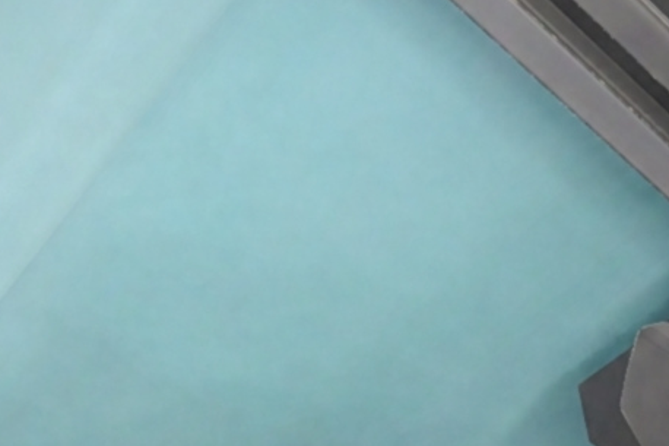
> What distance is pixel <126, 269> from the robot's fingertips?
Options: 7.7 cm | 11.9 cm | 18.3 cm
11.9 cm
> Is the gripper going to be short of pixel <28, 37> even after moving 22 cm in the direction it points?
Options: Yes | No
No
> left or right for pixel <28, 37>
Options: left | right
left
